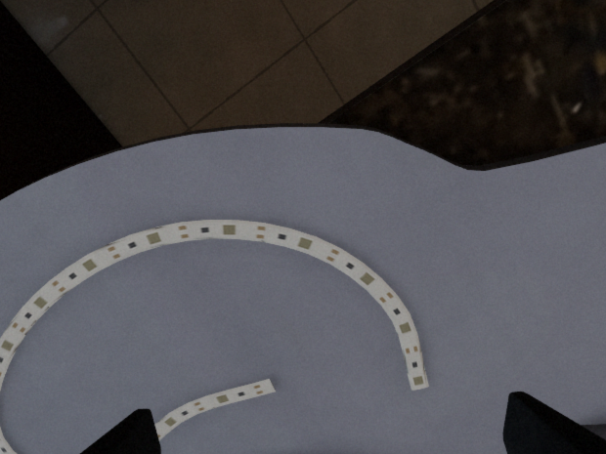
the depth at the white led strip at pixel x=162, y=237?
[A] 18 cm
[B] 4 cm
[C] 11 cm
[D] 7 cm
A
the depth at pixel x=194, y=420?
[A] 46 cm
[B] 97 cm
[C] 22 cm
C
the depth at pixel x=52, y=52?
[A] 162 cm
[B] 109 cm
B
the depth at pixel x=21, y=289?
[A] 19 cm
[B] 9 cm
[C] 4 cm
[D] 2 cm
A
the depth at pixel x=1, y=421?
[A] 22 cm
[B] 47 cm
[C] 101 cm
A
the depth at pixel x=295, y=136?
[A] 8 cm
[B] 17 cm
B
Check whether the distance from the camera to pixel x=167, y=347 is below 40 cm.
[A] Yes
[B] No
A
